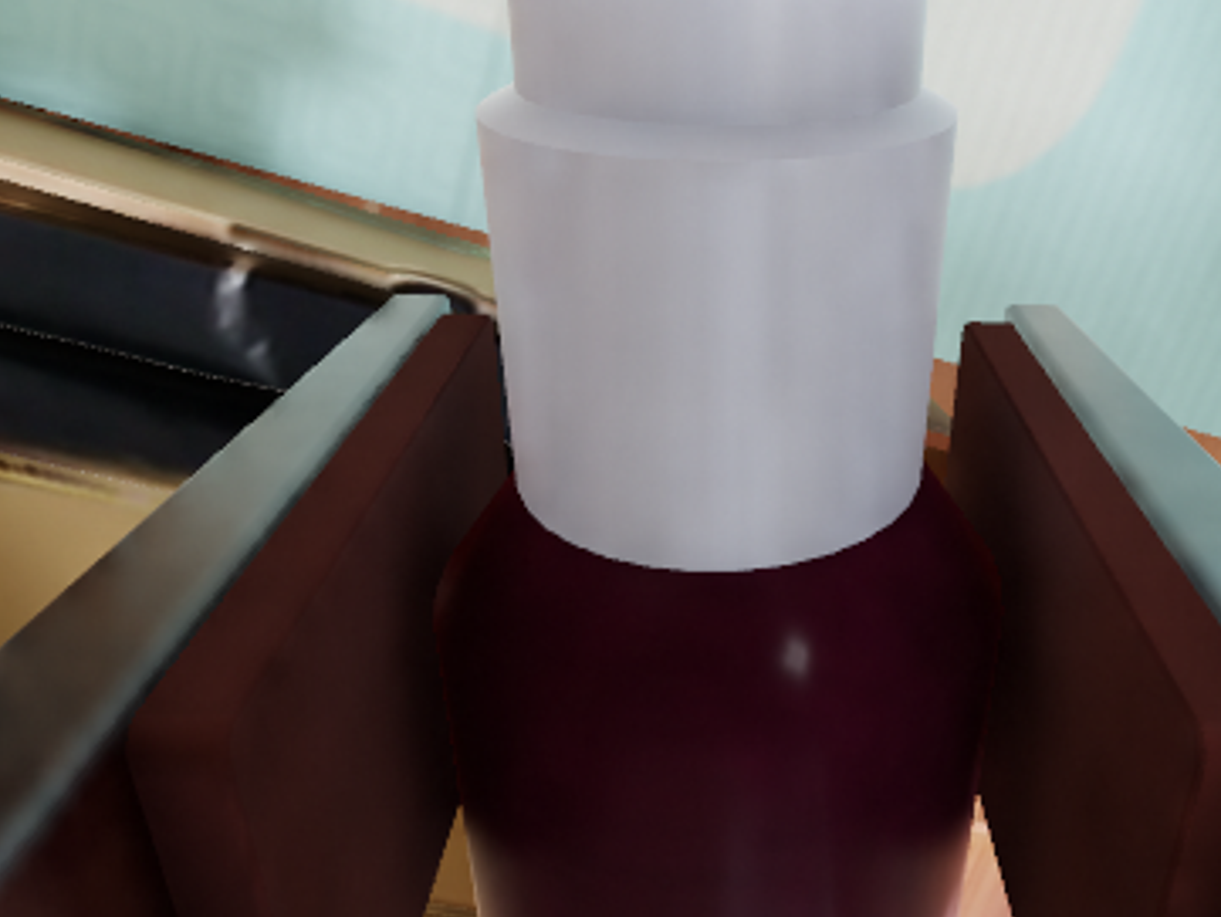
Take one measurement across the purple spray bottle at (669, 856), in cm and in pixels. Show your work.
True size ≈ 2.7 cm
Endpoints: (470, 861), (970, 849)
Size in the image = sqrt((970 - 470)^2 + (861 - 849)^2) = 500 px
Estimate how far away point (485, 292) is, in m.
0.23
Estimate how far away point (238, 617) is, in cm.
3.8
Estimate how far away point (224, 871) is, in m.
0.04
